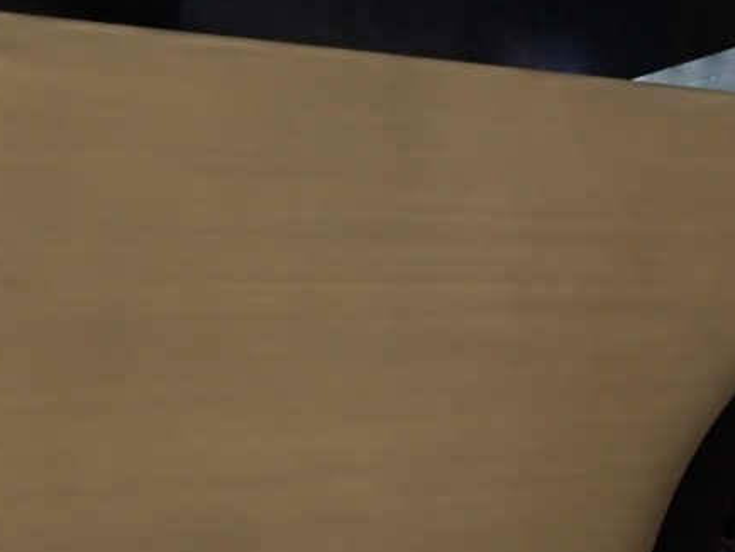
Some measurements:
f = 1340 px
[request] How far does point (703, 48) sit from point (727, 65), in centimeters?
[reply] 39.6 cm
[request] What distance separates point (727, 85) from the camera, in centimeters?
[reply] 103.0 cm
[request] what depth is point (703, 48) at
Measure in centimeters.
[reply] 141.3 cm
[request] Assess if point (727, 65) is at a larger distance from the camera than point (730, 442).
[reply] yes
